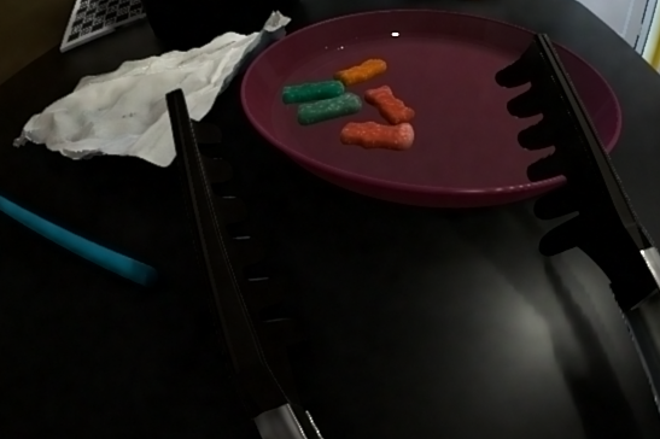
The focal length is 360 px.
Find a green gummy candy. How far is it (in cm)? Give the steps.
Position in the image: (334, 87)
Opposite edges: (282, 95), (343, 88)
Size in pixels = sqrt((343 - 282)**2 + (95 - 88)**2) = 61 px
Actual size ~ 3.1 cm
Depth = focal length * actual size / size in pixels = 360 * 3.1 / 61 = 18.3 cm
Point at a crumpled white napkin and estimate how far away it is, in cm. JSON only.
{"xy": [136, 107], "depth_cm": 17.5}
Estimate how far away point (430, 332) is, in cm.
9.1
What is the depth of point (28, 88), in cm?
26.5
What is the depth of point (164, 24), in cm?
27.9
